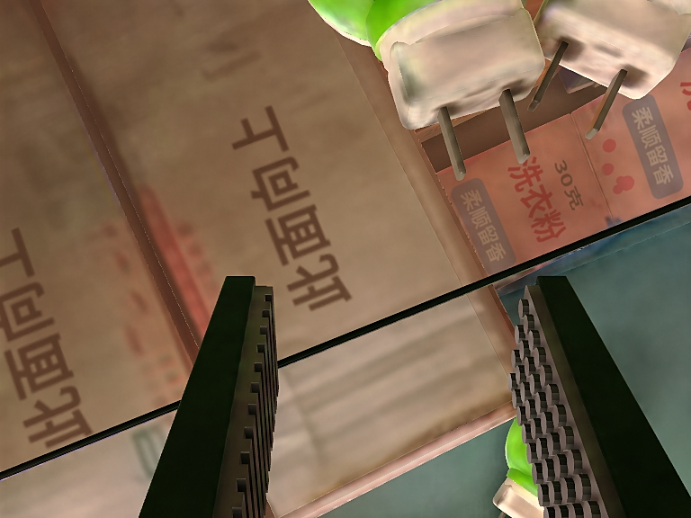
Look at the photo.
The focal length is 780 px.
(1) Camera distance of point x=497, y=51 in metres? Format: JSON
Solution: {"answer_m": 0.144}
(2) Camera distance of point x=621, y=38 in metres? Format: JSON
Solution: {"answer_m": 0.145}
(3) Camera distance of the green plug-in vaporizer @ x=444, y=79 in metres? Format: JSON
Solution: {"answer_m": 0.143}
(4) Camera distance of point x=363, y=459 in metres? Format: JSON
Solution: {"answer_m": 0.257}
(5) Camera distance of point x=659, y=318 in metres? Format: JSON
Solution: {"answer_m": 0.438}
